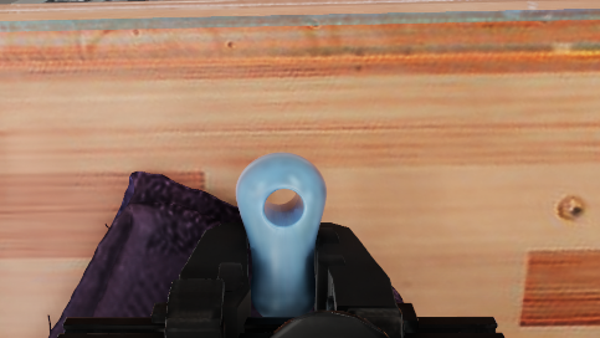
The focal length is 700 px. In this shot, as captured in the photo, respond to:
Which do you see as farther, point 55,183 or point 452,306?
point 452,306

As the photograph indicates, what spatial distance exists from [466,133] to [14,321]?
0.169m

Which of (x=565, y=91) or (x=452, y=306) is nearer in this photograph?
(x=565, y=91)

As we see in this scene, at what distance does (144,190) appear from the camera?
22.4cm

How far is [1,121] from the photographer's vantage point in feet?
0.720

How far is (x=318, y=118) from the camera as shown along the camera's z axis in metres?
0.224

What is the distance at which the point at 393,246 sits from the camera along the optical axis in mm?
241

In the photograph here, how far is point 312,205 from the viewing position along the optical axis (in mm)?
178

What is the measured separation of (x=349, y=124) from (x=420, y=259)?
5.5 cm

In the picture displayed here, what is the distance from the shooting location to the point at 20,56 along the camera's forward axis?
21.2 cm

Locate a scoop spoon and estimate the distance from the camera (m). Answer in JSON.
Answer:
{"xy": [283, 225], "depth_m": 0.179}

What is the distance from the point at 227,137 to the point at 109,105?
1.52 inches

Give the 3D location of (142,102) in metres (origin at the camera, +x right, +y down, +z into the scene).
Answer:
(-0.050, -0.021, 0.219)

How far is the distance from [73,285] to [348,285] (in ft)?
0.392

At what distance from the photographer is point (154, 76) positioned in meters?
0.217

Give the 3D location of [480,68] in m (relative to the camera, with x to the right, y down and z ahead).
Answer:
(0.056, -0.031, 0.221)

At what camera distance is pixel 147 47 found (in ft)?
0.700
